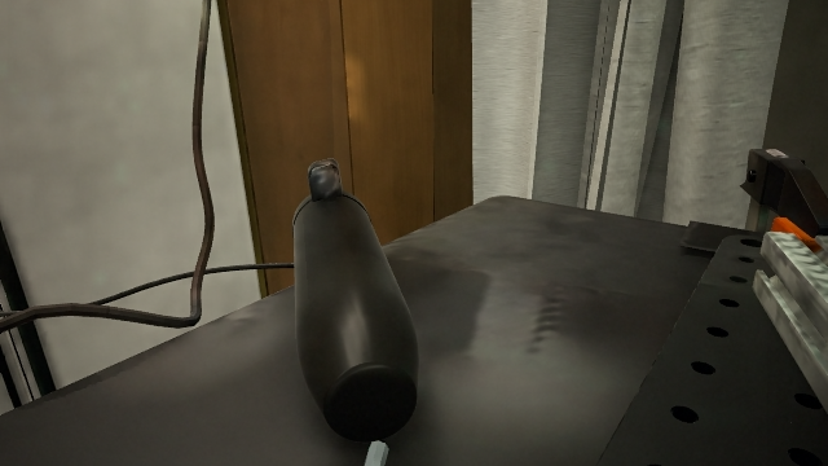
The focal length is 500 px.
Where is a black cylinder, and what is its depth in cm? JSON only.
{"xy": [373, 312], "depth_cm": 14.4}
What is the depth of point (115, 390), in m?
0.172
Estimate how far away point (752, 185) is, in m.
0.291
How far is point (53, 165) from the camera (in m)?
0.988
